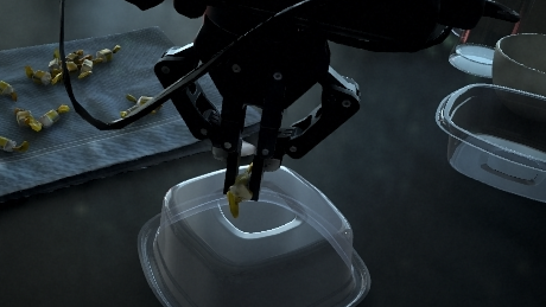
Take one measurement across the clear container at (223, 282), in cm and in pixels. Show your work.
True size ≈ 16.3 cm
Edges: (154, 294), (346, 218)
Apparent size = √((346 − 154)² + (294 − 218)²) = 206 px
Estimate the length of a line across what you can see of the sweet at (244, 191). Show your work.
True size ≈ 1.6 cm
Edges: (234, 184), (252, 196)
Apparent size = √((252 − 234)² + (196 − 184)²) = 22 px
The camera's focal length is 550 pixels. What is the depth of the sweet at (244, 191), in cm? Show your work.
Depth = focal length × true size / apparent size = 550 × 1.6 / 22 = 40.0 cm
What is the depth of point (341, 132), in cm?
67.7
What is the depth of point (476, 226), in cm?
54.2
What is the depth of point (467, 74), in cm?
86.0
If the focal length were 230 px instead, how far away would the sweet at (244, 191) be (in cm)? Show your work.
Depth = focal length × true size / apparent size = 230 × 1.6 / 22 = 16.7 cm
